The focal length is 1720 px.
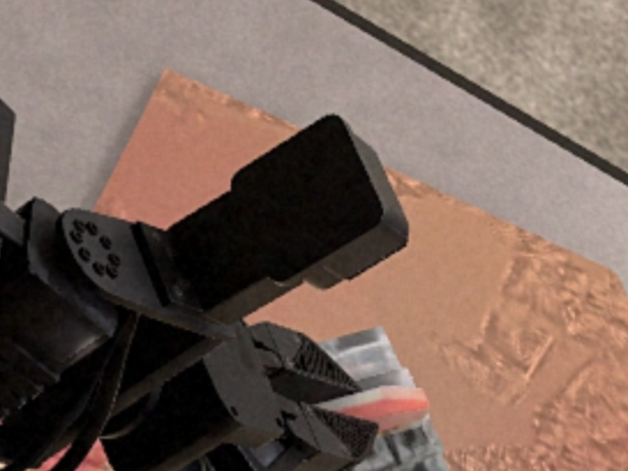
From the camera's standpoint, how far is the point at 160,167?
3.229 ft

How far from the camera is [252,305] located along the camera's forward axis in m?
0.61

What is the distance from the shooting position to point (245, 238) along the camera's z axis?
0.60 meters

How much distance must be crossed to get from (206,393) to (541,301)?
41.5cm

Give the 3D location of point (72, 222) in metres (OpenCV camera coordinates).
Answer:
(-0.079, -0.004, 0.565)

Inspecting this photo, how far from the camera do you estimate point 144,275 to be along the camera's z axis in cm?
58.7

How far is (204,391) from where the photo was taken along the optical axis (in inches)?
25.24

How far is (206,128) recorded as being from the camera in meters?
1.01

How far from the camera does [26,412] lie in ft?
2.12

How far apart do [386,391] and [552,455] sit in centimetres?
20.3

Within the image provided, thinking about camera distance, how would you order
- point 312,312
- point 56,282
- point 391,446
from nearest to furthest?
point 56,282
point 391,446
point 312,312

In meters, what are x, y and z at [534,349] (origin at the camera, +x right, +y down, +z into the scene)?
(0.126, 0.065, 1.000)

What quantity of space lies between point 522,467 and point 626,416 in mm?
79

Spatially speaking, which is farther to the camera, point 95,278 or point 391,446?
point 391,446

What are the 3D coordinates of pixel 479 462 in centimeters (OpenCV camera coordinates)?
(8.9, 12.3, 95.3)

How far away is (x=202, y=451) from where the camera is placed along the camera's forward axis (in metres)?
0.65

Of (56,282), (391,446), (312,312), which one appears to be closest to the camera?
(56,282)

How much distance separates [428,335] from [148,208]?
173 millimetres

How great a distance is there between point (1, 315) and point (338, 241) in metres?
0.12

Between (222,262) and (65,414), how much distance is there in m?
0.08

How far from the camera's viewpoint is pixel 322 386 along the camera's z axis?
0.78 meters

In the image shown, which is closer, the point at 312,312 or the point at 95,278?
the point at 95,278

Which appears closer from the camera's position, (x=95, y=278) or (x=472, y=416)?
(x=95, y=278)
